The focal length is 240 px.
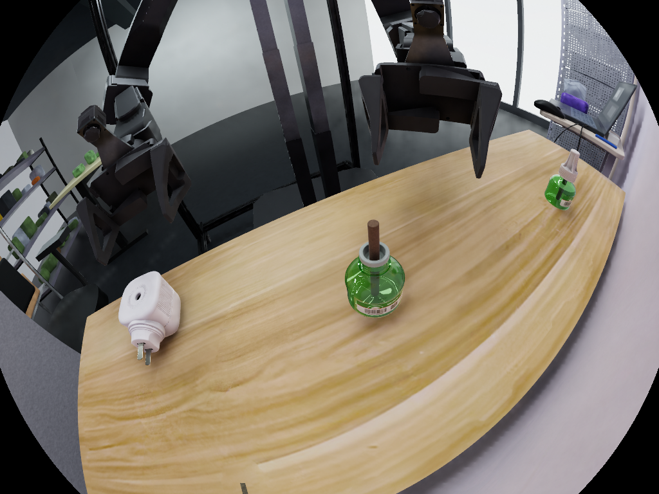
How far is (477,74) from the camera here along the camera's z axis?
14.6cm

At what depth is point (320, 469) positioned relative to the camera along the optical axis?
0.113 metres

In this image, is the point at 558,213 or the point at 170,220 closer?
the point at 170,220

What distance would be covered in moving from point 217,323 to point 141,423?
137 mm

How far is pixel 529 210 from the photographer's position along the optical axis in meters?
0.237

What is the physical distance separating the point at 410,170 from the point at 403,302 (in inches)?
8.45

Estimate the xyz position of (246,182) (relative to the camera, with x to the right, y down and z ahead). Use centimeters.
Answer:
(-65.5, -51.2, 179.4)

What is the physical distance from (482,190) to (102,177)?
0.474 m

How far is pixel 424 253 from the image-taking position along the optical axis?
0.734ft

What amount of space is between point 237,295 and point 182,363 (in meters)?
0.089

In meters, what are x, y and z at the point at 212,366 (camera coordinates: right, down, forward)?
(-0.101, 0.104, 0.175)

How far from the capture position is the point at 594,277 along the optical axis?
152 mm

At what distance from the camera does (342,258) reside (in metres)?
0.236

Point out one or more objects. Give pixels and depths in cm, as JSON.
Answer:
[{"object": "white mosquito repellent heater", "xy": [154, 321], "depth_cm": 17.4}, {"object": "green liquid bottle", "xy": [556, 190], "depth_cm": 21.9}]

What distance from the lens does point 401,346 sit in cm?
16.7

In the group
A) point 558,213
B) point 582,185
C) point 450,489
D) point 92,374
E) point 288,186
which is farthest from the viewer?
point 288,186

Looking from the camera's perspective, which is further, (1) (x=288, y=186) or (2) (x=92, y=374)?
(1) (x=288, y=186)

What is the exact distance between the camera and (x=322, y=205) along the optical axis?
0.983ft
